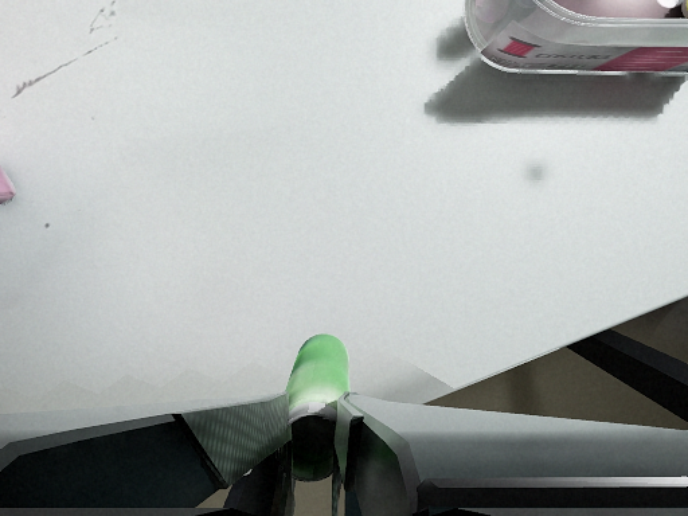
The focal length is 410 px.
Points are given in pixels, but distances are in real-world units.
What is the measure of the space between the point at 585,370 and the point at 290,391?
1.150 metres

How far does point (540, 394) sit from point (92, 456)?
1185 millimetres

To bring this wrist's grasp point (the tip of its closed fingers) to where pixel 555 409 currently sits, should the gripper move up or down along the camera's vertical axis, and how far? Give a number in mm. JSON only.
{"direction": "down", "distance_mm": 345}

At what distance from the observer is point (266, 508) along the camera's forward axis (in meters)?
0.074

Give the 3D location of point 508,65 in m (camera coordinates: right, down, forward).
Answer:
(0.080, -0.094, 0.201)

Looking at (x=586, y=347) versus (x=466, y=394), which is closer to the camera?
(x=586, y=347)

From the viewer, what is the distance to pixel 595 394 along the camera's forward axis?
3.416 ft

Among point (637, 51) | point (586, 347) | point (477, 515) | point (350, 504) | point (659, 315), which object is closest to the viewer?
point (477, 515)

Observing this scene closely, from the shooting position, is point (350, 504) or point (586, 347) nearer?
point (350, 504)

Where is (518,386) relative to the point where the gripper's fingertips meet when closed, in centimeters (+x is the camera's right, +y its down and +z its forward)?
(44.4, 28.6, 95.0)

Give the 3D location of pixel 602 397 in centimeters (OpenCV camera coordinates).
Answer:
(64.9, 34.9, 104.2)

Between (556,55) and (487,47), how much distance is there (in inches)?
1.24

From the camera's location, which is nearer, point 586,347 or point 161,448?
point 161,448

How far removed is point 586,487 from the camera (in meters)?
0.017

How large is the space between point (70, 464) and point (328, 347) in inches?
3.84

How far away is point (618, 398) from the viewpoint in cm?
104.1

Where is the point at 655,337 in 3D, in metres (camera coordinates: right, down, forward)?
(0.767, 0.197, 1.023)

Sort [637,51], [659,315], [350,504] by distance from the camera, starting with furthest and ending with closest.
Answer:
[659,315] → [637,51] → [350,504]

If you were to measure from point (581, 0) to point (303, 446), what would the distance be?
23.4 centimetres

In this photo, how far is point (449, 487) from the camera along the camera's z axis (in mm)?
17

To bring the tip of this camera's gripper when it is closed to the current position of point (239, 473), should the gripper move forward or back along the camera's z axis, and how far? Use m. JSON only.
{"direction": "back", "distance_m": 0.041}

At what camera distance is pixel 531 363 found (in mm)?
1035

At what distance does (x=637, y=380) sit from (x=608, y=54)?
1.612 feet

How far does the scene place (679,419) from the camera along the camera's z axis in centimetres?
104.5

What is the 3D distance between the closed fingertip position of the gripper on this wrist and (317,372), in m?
0.011

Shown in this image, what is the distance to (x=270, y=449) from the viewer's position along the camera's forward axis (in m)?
0.067

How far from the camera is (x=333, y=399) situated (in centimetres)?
8.8
